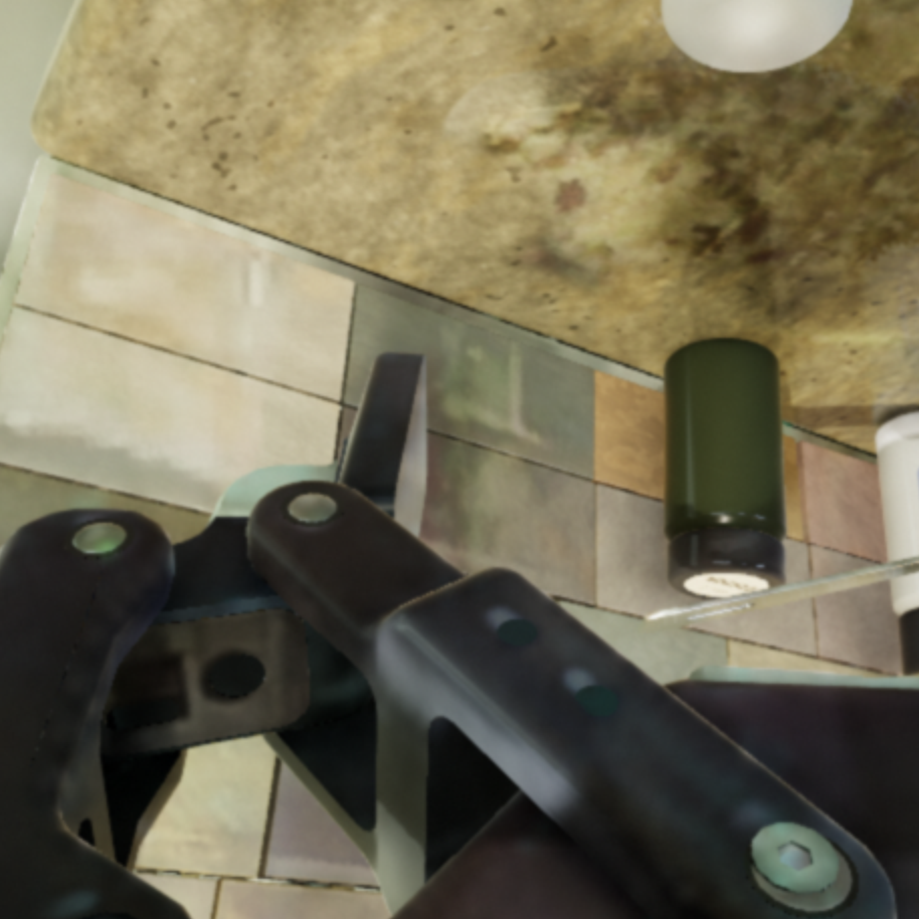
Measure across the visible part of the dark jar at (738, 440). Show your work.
Physical size ≈ 4.4 cm
Edge pixels: (663, 440), (783, 440)
Size in pixels = 783 - 663 = 120 px
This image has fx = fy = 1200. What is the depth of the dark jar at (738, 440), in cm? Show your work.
Distance = focal length · physical size / size in pixels = 1200 · 4.4 / 120 = 44.0 cm
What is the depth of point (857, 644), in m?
0.482
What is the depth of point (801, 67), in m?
0.324
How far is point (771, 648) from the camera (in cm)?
46.0
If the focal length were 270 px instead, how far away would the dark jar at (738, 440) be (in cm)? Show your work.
Distance = focal length · physical size / size in pixels = 270 · 4.4 / 120 = 9.9 cm
